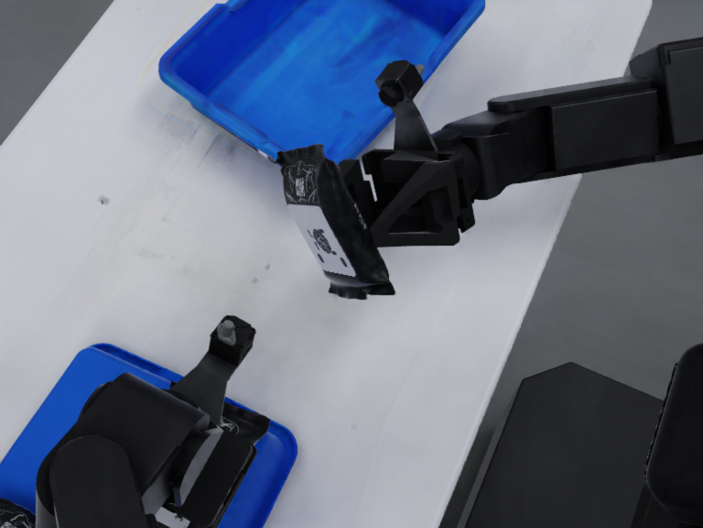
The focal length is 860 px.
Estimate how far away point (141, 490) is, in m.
0.47
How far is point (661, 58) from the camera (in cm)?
77.6
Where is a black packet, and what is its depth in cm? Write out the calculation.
Pixel: (329, 205)
Endpoints: (295, 148), (366, 299)
Size in the image = √((366 − 295)² + (299 − 148)²) = 167 px
True size ≈ 12.9 cm
Distance from the camera = focal length × true size / size in the image = 860 × 12.9 / 167 = 66.4 cm
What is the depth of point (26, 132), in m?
0.97
